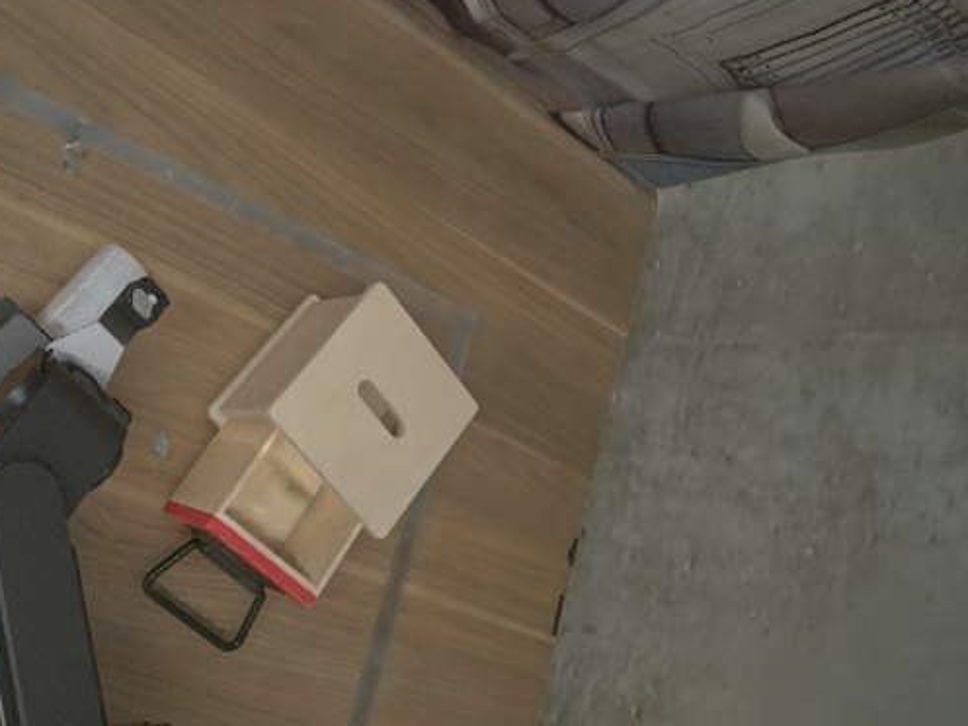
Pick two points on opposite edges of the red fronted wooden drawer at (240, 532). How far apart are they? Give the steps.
Physical span ≈ 14.2 cm
Edge pixels: (177, 486), (321, 591)
Span in the image = √((321 - 177)² + (591 - 486)²) = 178 px
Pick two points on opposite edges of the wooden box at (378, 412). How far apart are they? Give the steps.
Physical span ≈ 18.1 cm
Edge pixels: (271, 333), (441, 458)
Span in the image = √((441 - 271)² + (458 - 333)²) = 211 px
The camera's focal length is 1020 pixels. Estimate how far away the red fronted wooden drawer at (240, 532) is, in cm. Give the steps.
Distance = focal length × physical span / span in the image = 1020 × 14.2 / 178 = 81.4 cm
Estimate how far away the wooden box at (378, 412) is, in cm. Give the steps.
Distance = focal length × physical span / span in the image = 1020 × 18.1 / 211 = 87.5 cm
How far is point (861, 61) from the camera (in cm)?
85.1
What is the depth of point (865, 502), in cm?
87.2
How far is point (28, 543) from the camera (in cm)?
52.1
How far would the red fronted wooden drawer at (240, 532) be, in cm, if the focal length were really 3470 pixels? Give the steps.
Distance = focal length × physical span / span in the image = 3470 × 14.2 / 178 = 276.8 cm
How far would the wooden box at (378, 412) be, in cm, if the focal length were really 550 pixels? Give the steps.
Distance = focal length × physical span / span in the image = 550 × 18.1 / 211 = 47.2 cm
